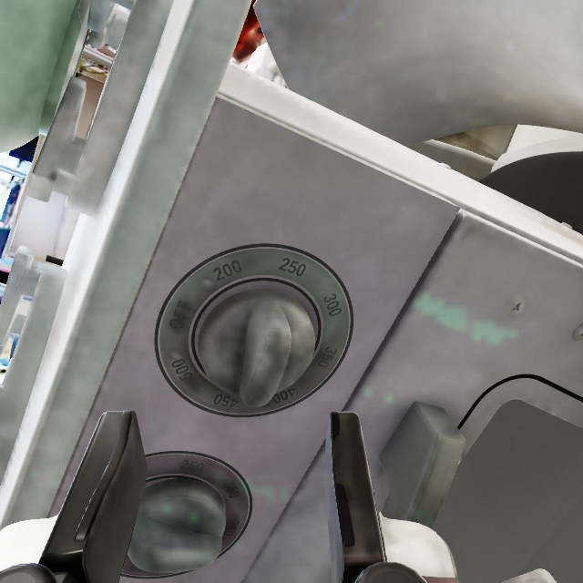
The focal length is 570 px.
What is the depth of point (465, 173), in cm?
70.2
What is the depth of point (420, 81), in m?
0.501
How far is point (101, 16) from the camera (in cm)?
19.4
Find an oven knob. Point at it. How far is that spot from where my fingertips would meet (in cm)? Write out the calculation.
Where the fingertips would meet: pixel (234, 434), depth ≈ 12.9 cm
Oven knob: pixel (256, 322), depth ≈ 15.0 cm
Ahead = object depth - fingertip depth = 15.0 - 12.9 = 2.1 cm
Right of the fingertips ≈ 0.4 cm
Down from the fingertips ≈ -2.4 cm
Straight-line distance = √(ahead² + right² + down²) = √(2.1² + 0.4² + (-2.4)²) = 3.2 cm
